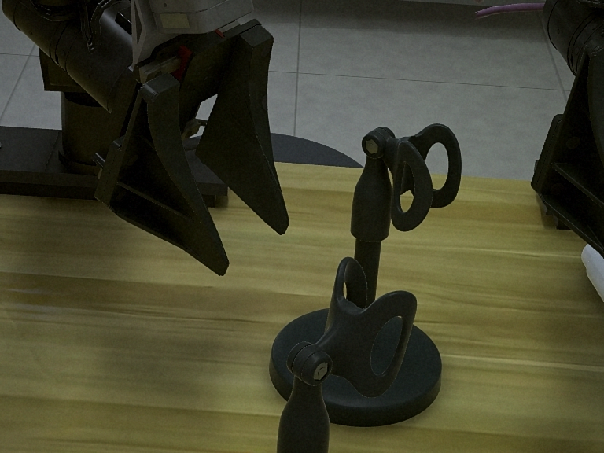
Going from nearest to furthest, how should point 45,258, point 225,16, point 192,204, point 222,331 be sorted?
point 225,16 → point 192,204 → point 222,331 → point 45,258

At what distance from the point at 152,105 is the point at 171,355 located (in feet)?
0.789

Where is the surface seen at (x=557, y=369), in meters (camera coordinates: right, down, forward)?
(0.174, 0.097, 0.928)

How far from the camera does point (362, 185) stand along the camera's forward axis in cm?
83.1

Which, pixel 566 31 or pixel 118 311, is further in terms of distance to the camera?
pixel 118 311

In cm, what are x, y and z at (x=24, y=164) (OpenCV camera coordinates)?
(-21.8, -4.9, 107.4)

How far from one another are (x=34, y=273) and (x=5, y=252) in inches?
1.40

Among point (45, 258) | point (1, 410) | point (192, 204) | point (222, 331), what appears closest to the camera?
point (192, 204)

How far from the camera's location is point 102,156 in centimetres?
79.7

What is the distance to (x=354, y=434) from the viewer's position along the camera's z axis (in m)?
0.856

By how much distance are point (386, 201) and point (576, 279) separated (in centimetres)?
25.4

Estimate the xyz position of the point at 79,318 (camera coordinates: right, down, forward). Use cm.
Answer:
(-15.4, 6.3, 94.4)

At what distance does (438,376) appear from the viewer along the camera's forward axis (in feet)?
2.920

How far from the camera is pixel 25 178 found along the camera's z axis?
3.506 ft

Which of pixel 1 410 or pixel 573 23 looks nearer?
pixel 573 23

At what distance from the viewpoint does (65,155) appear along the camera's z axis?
107.6 centimetres

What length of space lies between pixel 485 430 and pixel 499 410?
2.4cm

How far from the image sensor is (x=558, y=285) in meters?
1.018

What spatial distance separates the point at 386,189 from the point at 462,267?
0.720ft

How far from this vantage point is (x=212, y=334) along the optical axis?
0.938 meters

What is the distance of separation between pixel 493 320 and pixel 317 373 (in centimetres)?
37.5

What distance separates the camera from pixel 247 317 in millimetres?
958
